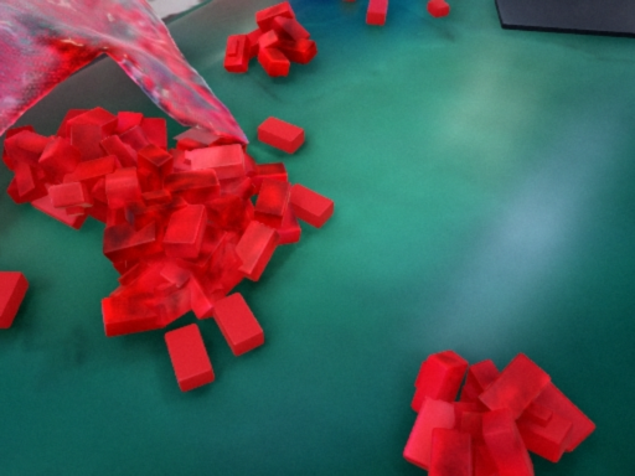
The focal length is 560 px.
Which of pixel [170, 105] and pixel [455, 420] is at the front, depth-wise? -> pixel [455, 420]
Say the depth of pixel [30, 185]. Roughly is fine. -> ~23 centimetres
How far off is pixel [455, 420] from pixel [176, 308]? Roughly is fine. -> ~10 centimetres
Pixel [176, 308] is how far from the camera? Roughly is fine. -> ~20 centimetres
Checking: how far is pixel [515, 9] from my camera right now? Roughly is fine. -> ~37 centimetres
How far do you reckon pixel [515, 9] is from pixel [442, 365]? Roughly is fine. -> ~29 centimetres
